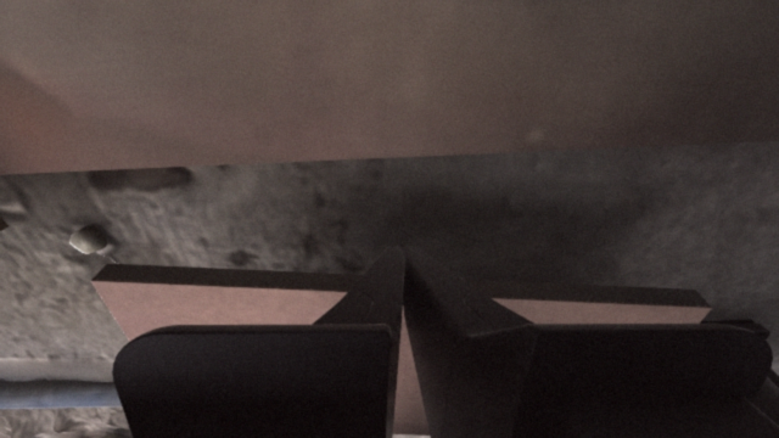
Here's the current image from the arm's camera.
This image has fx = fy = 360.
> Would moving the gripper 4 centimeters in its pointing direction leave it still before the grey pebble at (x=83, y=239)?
Yes
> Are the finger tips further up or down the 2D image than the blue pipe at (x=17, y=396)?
Up
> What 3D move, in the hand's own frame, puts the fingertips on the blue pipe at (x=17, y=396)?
23.8 centimeters to the left; 13.6 centimeters down; 7.9 centimeters forward
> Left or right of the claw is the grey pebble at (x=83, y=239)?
Left
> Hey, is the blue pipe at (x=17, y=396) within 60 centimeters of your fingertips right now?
Yes
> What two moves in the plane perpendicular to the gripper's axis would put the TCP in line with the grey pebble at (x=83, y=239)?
13.8 centimeters to the left; 1.3 centimeters down
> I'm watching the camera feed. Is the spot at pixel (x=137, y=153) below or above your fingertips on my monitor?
Above
